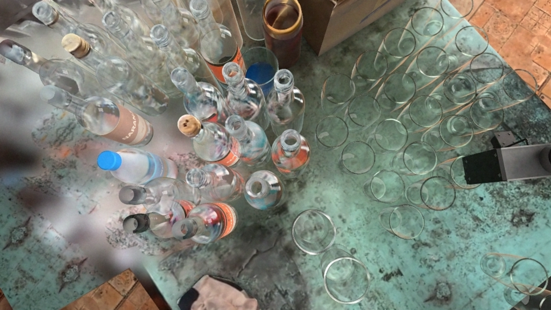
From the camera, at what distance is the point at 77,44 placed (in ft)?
1.486

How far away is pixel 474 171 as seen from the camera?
0.480 metres

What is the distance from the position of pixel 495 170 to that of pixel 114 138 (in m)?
0.622

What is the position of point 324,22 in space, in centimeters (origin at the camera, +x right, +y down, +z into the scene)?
(9.0, -24.4, 60.1)

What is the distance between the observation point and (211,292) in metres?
0.663

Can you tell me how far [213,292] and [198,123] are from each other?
0.394 m

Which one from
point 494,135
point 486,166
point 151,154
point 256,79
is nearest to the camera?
point 486,166

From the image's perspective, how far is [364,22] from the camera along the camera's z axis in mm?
702

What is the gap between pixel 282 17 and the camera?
63.5 centimetres

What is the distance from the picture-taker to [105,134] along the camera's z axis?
580 mm

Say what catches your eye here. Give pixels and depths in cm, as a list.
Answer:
- glass bottle [273,192]: 51.4 cm
- clear glass container [482,121]: 64.9 cm
- clear cylinder [501,265]: 58.0 cm

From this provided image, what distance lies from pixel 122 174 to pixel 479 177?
54.2 cm

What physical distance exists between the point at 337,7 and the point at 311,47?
0.190m

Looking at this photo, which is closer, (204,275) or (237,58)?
(237,58)

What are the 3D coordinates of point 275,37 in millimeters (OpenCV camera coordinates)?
(0, -210, 586)

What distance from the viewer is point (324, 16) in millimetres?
585

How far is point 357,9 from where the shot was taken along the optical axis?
0.603 meters

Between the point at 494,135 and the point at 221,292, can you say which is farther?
the point at 221,292
